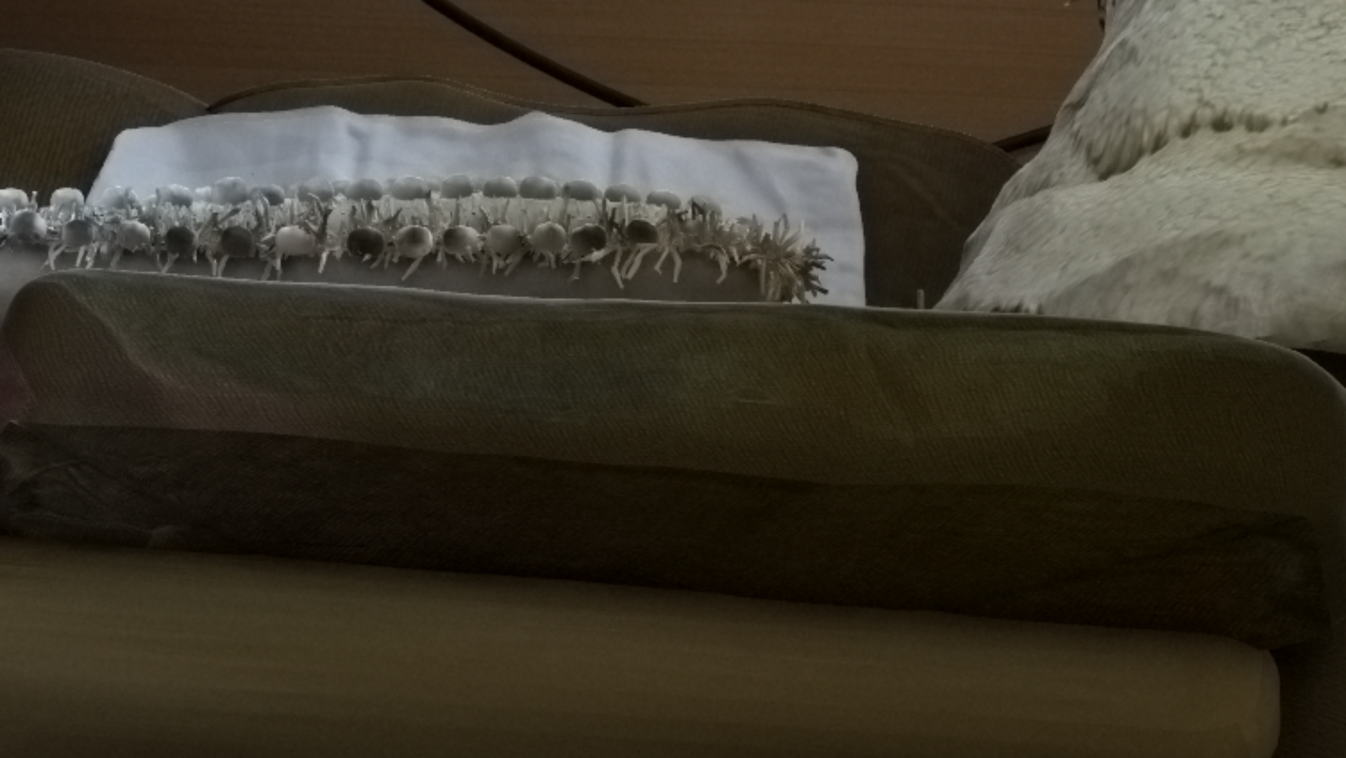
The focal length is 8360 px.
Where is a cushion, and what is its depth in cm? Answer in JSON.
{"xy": [885, 446], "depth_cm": 414.1}
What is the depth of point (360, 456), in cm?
414.9
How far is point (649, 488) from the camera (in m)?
4.152
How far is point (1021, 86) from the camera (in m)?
5.952
